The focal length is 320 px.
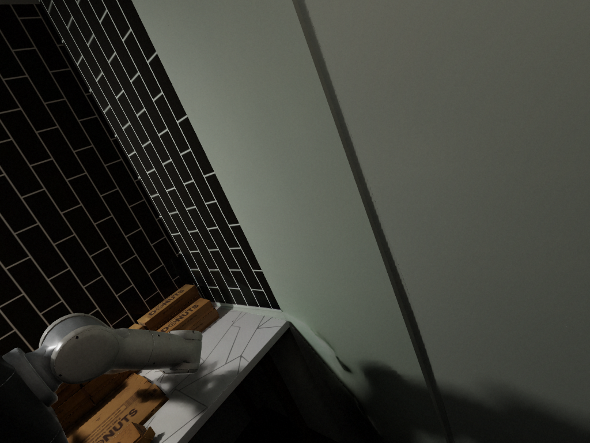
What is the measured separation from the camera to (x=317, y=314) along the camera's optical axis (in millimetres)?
1125

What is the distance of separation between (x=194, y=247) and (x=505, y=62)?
1.331 meters

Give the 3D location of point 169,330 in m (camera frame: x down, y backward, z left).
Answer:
(0.464, -1.359, 0.538)

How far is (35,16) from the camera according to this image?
4.204ft

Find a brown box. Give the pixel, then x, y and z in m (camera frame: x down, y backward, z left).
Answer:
(213, 316), at (0.443, -1.488, 0.381)

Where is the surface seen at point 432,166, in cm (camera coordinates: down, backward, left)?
(-11.4, -66.0, -28.6)

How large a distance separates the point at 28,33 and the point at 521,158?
5.696 ft

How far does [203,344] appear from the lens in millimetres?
1354

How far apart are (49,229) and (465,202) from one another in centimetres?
145.2

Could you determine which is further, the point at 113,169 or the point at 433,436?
the point at 113,169

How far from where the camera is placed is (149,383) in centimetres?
121.5

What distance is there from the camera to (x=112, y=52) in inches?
45.08

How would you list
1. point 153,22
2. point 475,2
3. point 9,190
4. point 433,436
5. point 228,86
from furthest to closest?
point 9,190 → point 433,436 → point 153,22 → point 228,86 → point 475,2

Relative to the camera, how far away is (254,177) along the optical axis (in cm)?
98.5

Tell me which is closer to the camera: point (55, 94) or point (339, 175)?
point (339, 175)

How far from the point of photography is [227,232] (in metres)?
1.262

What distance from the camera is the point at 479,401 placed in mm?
890

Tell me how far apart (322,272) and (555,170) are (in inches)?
24.97
